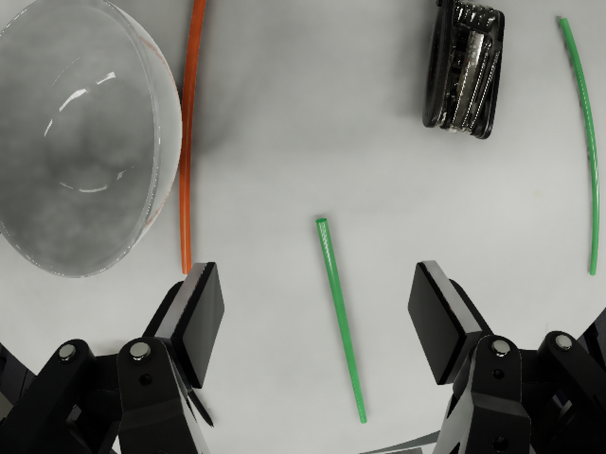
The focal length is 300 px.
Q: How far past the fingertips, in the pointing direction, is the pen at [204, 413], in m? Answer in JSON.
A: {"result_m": 0.081}
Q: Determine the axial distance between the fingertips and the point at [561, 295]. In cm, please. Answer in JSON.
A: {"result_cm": 8.7}
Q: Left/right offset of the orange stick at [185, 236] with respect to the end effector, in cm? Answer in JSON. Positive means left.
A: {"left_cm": 8.8}
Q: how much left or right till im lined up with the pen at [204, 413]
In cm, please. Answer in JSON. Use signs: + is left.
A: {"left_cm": 11.7}
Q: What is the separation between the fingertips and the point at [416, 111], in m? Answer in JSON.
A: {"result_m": 0.130}
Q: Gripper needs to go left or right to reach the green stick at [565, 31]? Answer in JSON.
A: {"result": "right"}
